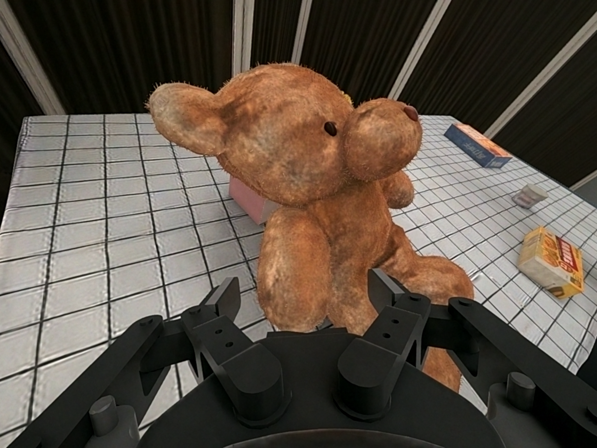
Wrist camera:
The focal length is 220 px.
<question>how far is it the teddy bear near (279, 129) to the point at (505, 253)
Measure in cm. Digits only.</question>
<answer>52.8</answer>
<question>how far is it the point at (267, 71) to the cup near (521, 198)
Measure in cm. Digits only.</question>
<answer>74.9</answer>
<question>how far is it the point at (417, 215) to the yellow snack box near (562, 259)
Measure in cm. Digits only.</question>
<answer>27.0</answer>
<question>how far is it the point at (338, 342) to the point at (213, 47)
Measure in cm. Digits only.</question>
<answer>87.8</answer>
